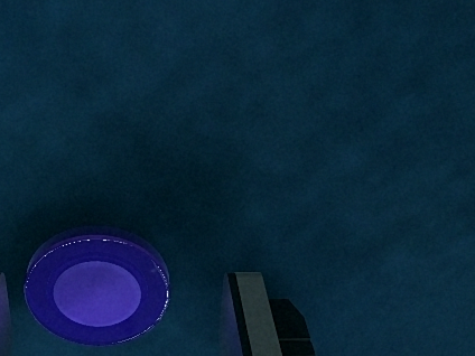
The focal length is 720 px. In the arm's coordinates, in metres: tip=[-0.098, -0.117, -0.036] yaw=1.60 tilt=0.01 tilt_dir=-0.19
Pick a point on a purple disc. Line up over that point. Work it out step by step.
Purple disc: pixel (81, 282)
Spot straight below the gripper: (115, 301)
Error right in the image ≈ -0.007 m
Error up in the image ≈ 0.005 m
Image right, in the arm's axes = (cos(yaw), sin(yaw)) = (cos(1.60), sin(1.60)) = (-0.029, 1.000)
Image up, in the arm's axes = (-sin(yaw), cos(yaw)) = (-1.000, -0.029)
Move = error right * image right + error up * image up = -0.007 * (-0.029, 1.000) + 0.005 * (-1.000, -0.029) = (-0.005, -0.007) m
Goal = tip + move = (-0.098, -0.117) + (-0.005, -0.007) = (-0.103, -0.124) m
Distance to move = sqrt((-0.005)^2 + (-0.007)^2) = 0.009 m
Lined up before the move (within 0.02 m)? 0.009 < 0.02, so yes
